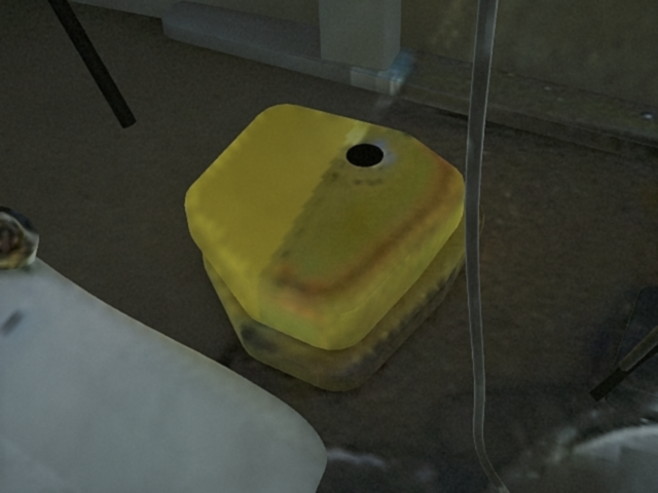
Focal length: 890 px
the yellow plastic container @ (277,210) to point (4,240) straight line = 0.221 m
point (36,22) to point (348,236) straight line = 0.649 m
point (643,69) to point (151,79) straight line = 0.548 m
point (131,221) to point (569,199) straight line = 0.422 m
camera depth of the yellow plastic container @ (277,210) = 0.744 m
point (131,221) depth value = 0.855 m
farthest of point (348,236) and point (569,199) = point (569,199)
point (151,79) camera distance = 1.039 m
